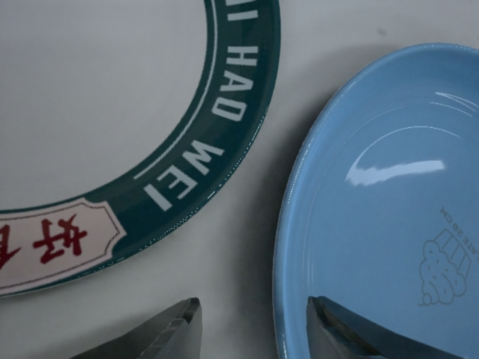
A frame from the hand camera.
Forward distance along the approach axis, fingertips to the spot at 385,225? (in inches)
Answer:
Something like 2.2 in.
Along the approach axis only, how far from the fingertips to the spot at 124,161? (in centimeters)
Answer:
Something like 3.9 cm.
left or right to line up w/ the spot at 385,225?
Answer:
Easy: right.
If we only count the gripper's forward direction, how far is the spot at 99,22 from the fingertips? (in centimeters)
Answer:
About 6.9 cm.
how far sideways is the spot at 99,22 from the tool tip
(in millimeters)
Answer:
Just about 50 mm to the left.
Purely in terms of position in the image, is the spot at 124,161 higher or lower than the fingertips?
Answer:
The spot at 124,161 is higher in the image.
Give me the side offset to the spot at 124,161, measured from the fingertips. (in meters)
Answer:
Close to 0.040 m to the left.
